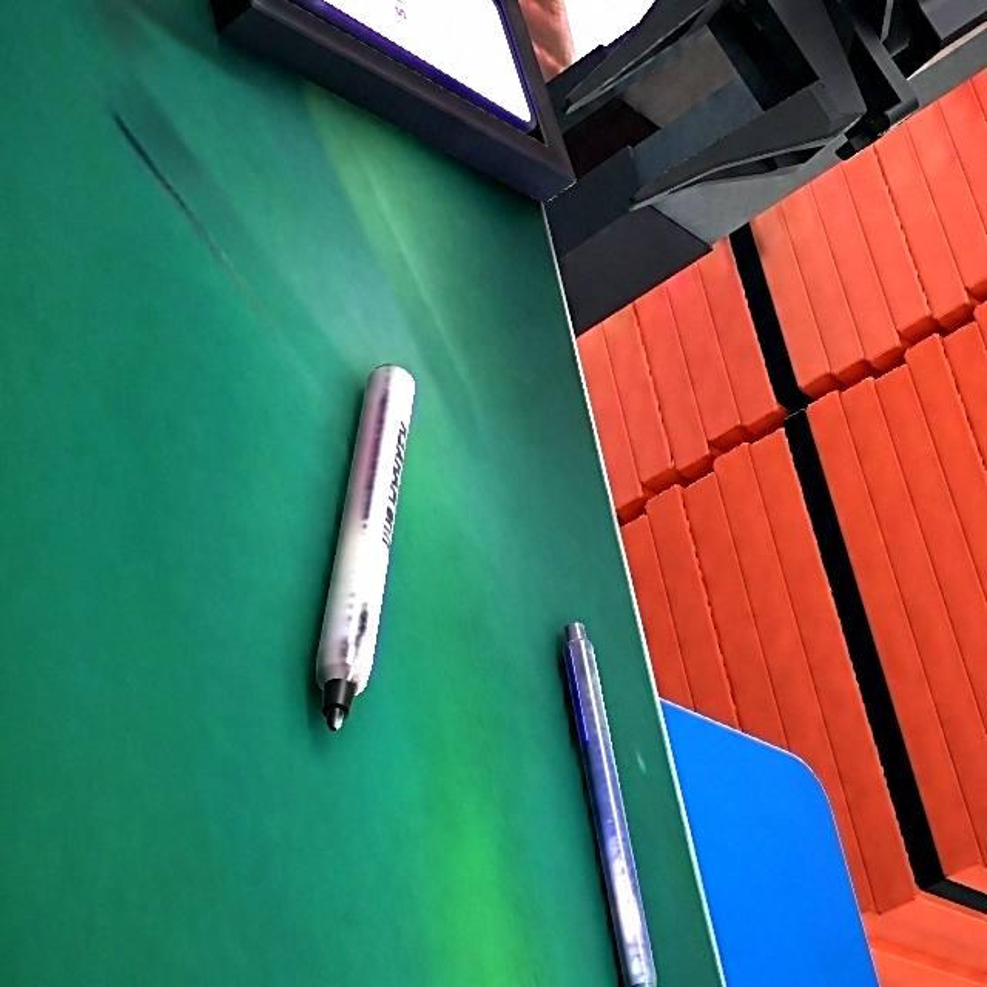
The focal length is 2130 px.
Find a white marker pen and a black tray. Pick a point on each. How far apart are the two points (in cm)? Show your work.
White marker pen: pixel (344, 662), depth ≈ 61.9 cm
Black tray: pixel (515, 156), depth ≈ 87.5 cm
Difference in the image plane ≈ 19.5 cm
Depth difference = 87.5 - 61.9 = 25.6 cm
Total distance = √(difference in the image plane² + depth difference²) = √(19.5² + 25.6²) = 32.2 cm
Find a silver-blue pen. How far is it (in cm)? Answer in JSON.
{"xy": [611, 805], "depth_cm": 70.5}
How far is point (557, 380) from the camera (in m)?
0.844
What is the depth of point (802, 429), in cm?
215.7
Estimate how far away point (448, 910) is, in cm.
62.6
